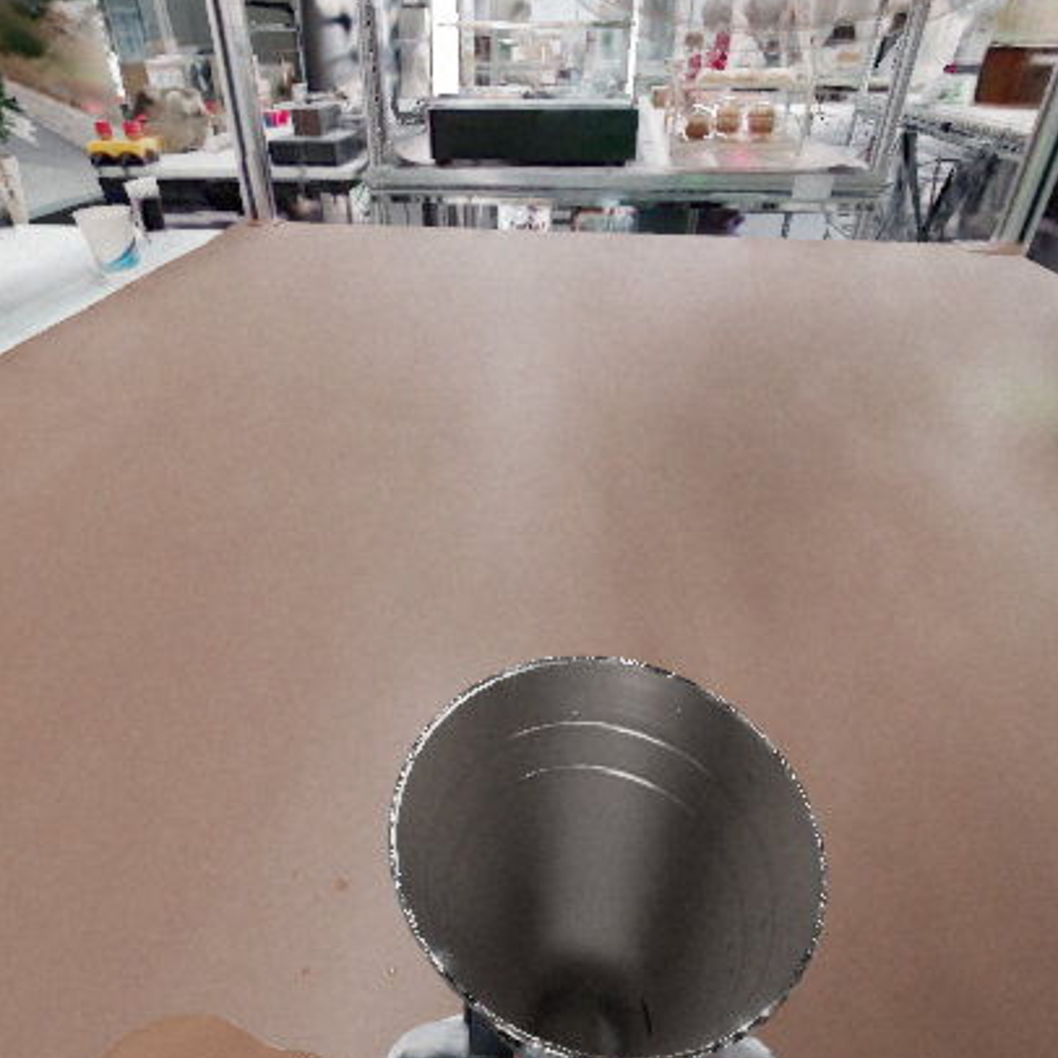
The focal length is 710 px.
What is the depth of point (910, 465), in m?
0.52
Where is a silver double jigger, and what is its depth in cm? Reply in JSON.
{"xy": [522, 895], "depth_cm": 10.7}
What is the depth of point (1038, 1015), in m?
0.23
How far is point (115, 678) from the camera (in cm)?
34.8
